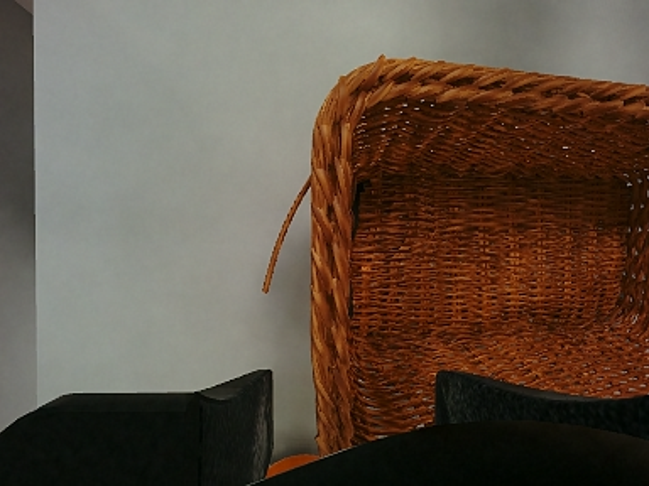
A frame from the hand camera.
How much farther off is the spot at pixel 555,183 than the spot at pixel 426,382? 0.042 m
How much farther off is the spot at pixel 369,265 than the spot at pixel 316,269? 0.088 m
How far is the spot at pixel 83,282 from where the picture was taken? 0.192 m
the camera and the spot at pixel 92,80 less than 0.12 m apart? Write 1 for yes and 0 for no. 0
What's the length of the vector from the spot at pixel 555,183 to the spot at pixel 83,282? 0.320 m
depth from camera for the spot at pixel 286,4 0.196 m
